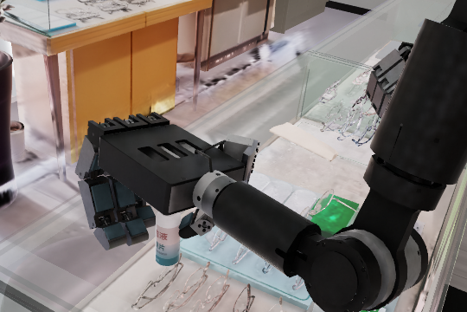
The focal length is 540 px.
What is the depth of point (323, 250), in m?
0.432
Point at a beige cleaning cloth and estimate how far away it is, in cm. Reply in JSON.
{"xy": [321, 146], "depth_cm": 102.6}
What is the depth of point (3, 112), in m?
2.082
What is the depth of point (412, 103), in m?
0.389
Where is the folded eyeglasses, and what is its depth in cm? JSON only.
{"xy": [359, 115], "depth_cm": 115.9}
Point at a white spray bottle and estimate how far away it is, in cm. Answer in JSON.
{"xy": [166, 229], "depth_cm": 65.1}
